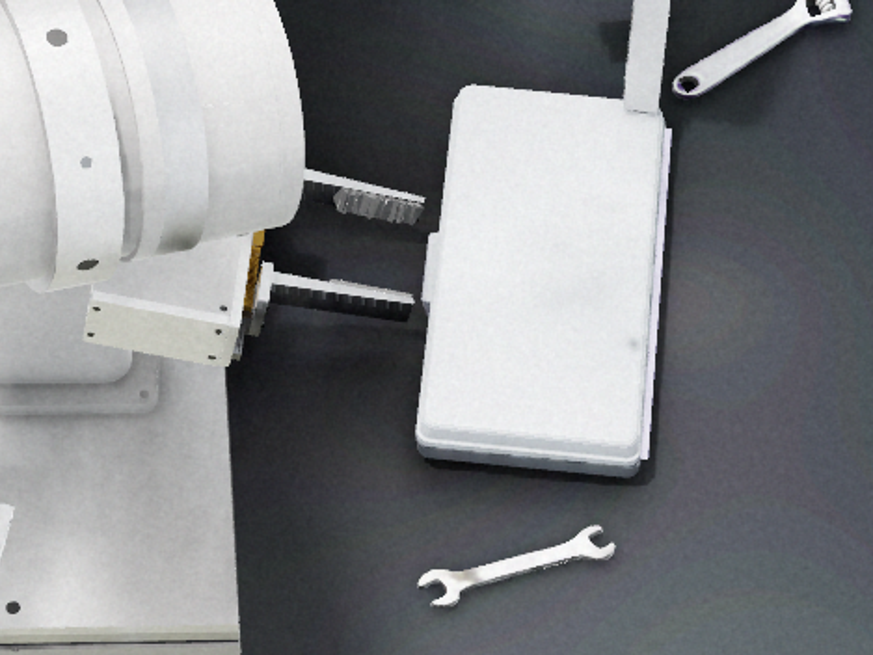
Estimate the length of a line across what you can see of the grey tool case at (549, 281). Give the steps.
True span: about 13.6 cm
Edge pixels: (424, 272), (660, 289)
Span in the image = sqrt((660 - 424)^2 + (289 - 272)^2) = 237 px
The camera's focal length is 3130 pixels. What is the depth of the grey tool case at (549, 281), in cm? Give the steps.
Distance from the camera = focal length * true span / span in the image = 3130 * 13.6 / 237 = 179.6 cm
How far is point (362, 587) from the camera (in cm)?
171.7
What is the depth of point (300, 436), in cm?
176.3
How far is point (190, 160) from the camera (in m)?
1.170
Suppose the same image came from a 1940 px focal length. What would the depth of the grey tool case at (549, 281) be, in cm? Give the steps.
Distance from the camera = focal length * true span / span in the image = 1940 * 13.6 / 237 = 111.3 cm
